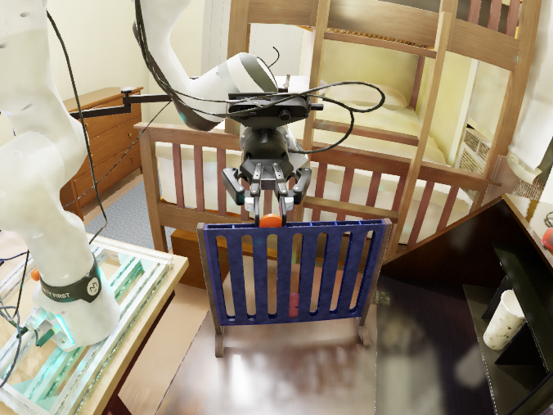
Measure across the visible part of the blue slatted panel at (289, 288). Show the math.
Real size ≈ 27.0 cm
Endpoints: (207, 290), (375, 286)
Size in the image = √((375 - 207)² + (290 - 286)²) = 168 px
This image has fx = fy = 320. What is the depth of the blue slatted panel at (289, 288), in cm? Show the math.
Depth = focal length × real size / size in the image = 320 × 27.0 / 168 = 51.4 cm
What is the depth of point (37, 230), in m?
0.335
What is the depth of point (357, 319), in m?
0.583
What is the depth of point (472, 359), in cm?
52.0
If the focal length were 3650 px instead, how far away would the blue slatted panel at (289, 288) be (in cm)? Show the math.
Depth = focal length × real size / size in the image = 3650 × 27.0 / 168 = 586.6 cm
